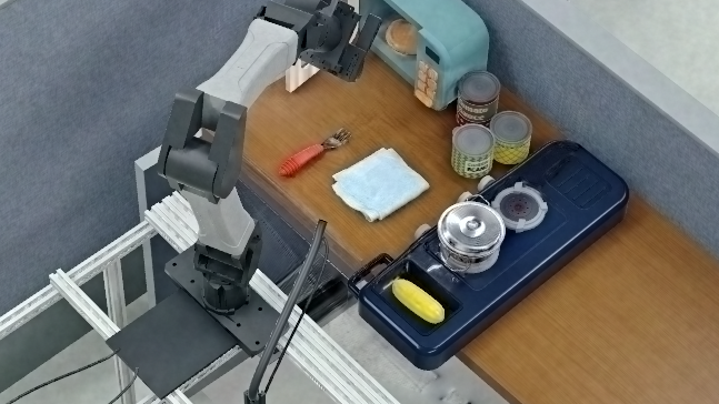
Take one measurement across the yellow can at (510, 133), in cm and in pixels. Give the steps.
Actual span ≈ 8.1 cm
Endpoints: (510, 110), (510, 163)
Span in the image = 163 - 110 = 53 px
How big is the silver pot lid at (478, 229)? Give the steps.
Actual span ≈ 9.6 cm
Endpoints: (438, 229), (505, 229)
Span in the image = 505 - 438 = 67 px
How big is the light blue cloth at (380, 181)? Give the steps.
Actual span ≈ 11.3 cm
Endpoints: (346, 204), (407, 165)
Span in the image = sqrt((407 - 346)^2 + (204 - 165)^2) = 72 px
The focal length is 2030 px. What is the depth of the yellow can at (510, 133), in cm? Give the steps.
Distance = focal length * actual span / span in the image = 2030 * 8.1 / 53 = 310.2 cm
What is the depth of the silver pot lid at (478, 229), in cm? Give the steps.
Distance = focal length * actual span / span in the image = 2030 * 9.6 / 67 = 290.9 cm
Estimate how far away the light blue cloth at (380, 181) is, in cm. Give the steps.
Distance = focal length * actual span / span in the image = 2030 * 11.3 / 72 = 318.6 cm
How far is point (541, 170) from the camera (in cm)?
302.1
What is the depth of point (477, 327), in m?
2.853
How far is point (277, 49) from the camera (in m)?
2.644
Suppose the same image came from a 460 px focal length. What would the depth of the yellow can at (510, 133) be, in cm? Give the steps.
Distance = focal length * actual span / span in the image = 460 * 8.1 / 53 = 70.3 cm
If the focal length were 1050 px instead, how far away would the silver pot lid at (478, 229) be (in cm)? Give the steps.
Distance = focal length * actual span / span in the image = 1050 * 9.6 / 67 = 150.4 cm
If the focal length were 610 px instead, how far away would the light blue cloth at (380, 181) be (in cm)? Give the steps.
Distance = focal length * actual span / span in the image = 610 * 11.3 / 72 = 95.7 cm
